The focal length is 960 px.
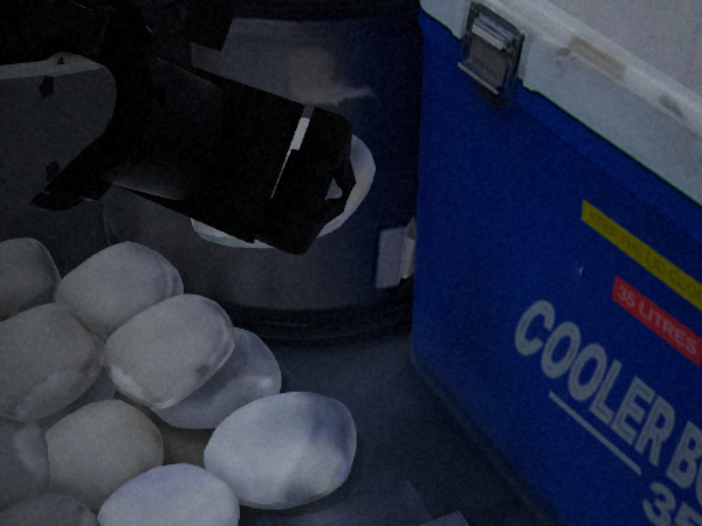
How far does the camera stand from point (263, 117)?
42.2 cm

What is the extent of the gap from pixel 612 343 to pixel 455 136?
168 millimetres

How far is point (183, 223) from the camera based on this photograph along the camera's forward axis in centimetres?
75.9

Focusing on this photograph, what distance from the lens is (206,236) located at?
1.684 ft

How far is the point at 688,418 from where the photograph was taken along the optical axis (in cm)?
49.2

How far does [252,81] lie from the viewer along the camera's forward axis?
0.658 meters

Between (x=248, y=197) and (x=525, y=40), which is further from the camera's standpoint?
(x=525, y=40)

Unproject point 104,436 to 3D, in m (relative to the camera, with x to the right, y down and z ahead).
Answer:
(-0.174, 0.123, 0.676)

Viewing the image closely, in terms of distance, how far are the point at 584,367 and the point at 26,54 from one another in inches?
14.75

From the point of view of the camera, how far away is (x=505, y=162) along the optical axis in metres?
0.568

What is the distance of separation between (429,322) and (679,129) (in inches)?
12.68

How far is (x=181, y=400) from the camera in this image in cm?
71.4

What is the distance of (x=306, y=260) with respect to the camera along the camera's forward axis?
2.476 feet

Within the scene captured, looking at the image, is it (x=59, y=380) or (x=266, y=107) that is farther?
(x=59, y=380)

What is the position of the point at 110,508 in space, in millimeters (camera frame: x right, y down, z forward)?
(-160, 163, 634)

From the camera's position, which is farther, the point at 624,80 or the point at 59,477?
the point at 59,477

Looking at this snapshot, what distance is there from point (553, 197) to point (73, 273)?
41.3cm

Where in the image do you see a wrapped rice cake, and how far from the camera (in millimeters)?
(195, 326), 709 millimeters
